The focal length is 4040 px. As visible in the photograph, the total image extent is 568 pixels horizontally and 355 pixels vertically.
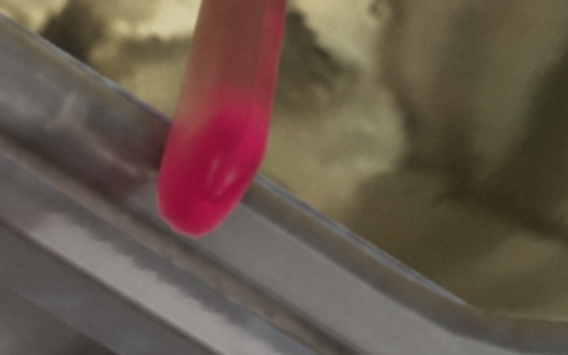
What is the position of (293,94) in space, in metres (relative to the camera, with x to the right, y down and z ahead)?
(0.001, -0.012, 0.561)

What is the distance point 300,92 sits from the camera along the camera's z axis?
1.843 ft

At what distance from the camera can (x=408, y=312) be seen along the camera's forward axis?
1.493ft

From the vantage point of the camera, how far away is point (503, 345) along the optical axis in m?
0.459

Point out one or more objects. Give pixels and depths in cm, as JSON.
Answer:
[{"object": "red handled spoon", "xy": [210, 116], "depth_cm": 42.2}]

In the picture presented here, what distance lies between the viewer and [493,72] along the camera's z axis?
22.47 inches

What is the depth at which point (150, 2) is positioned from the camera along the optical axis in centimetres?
55.6

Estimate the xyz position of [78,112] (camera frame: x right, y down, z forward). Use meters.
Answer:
(-0.023, -0.007, 0.445)

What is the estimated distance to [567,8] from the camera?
1.867 ft

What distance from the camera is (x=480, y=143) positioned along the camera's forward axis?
564 millimetres

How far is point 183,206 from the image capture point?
0.417 metres
